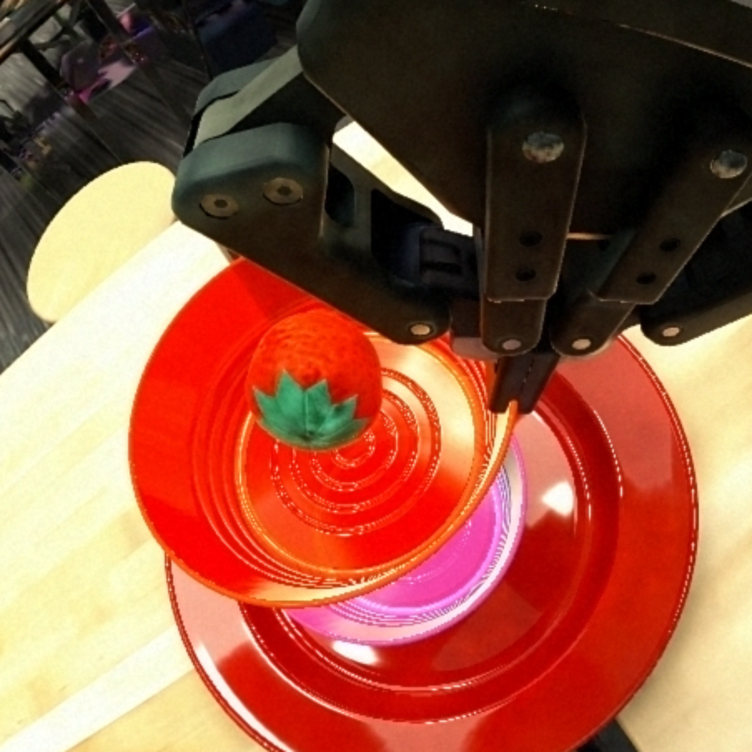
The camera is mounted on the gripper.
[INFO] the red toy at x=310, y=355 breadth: 4cm
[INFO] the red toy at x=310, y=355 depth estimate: 18cm
